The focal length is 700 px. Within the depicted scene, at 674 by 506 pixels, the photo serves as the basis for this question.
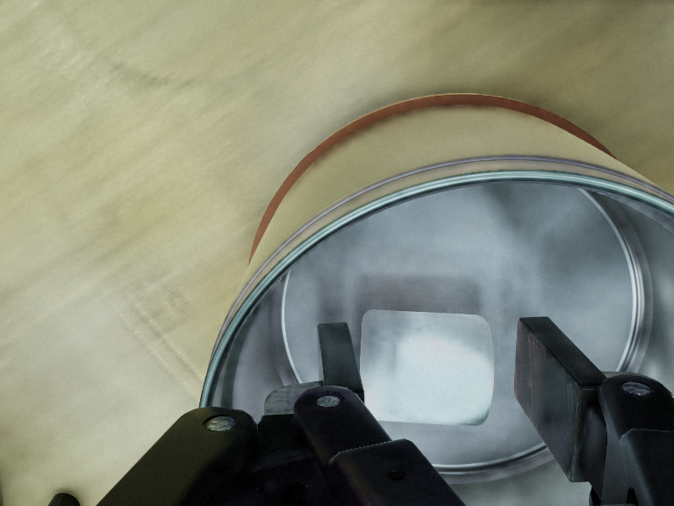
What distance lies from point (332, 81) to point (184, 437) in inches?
4.52

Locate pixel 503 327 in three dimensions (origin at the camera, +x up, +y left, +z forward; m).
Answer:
(-0.020, -0.045, 0.190)

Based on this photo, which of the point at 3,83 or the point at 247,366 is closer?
the point at 247,366

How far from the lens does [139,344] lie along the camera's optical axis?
0.223 m

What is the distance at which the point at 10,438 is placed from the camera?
0.238 meters

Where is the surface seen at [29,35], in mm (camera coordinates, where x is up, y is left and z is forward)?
(60, 85, 191)

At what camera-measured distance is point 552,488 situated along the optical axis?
190mm

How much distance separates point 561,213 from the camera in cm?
17.8

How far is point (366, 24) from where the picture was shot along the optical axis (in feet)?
0.614

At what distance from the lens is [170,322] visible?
0.723 feet

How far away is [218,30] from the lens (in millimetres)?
189

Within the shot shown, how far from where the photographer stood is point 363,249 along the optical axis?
0.183 metres

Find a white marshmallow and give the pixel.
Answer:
[418,379]

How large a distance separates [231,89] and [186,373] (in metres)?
0.093

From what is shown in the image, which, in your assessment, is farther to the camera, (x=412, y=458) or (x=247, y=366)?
(x=247, y=366)

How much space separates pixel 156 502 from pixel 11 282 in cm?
14.7

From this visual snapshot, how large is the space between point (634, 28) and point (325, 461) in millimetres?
146

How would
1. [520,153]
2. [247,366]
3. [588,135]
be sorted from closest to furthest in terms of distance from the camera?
[520,153], [247,366], [588,135]
